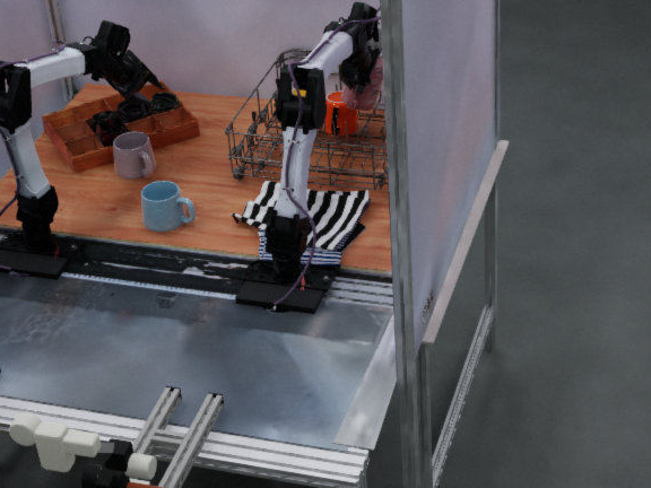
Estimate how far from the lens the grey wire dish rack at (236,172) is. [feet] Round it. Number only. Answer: 11
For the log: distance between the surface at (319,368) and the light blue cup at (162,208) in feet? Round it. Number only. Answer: 2
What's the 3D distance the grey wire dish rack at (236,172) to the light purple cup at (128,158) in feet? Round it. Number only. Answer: 1
